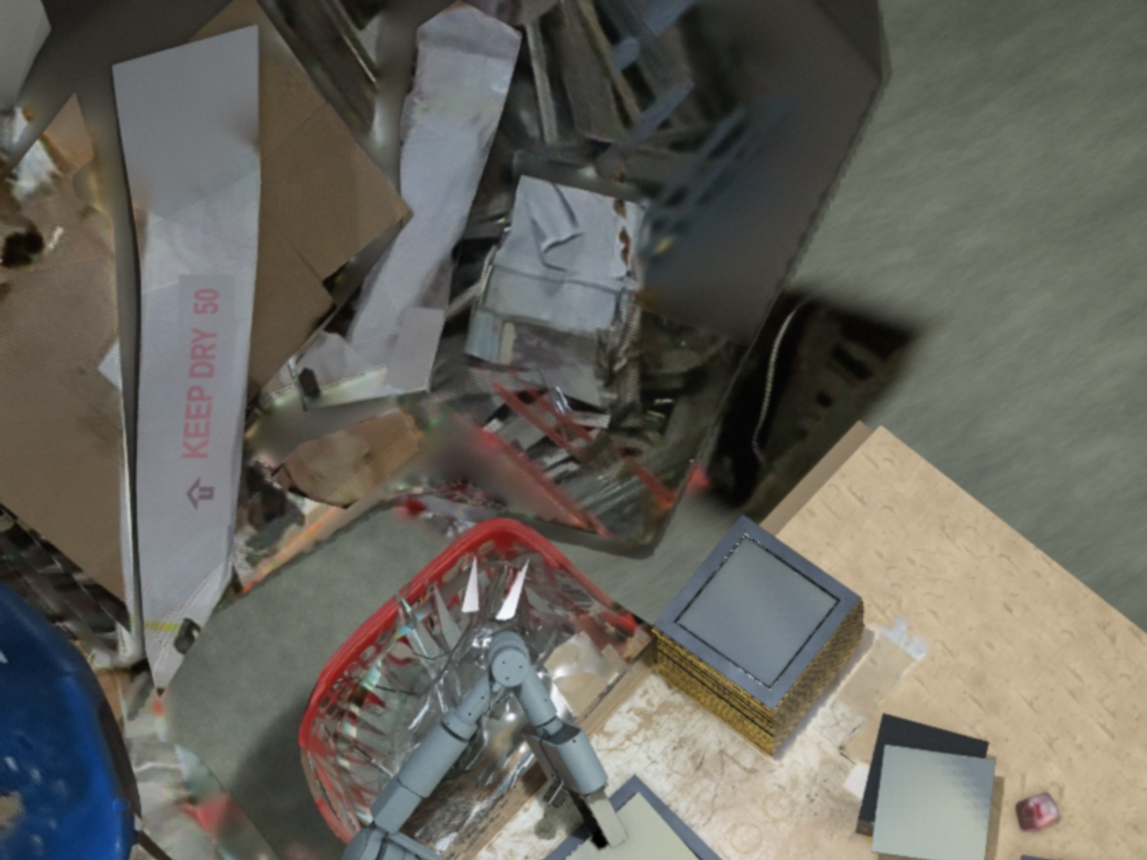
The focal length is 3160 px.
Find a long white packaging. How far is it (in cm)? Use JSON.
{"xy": [184, 362], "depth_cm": 555.2}
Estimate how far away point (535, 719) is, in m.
4.390
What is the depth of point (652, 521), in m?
5.529
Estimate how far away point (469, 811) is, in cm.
482.0
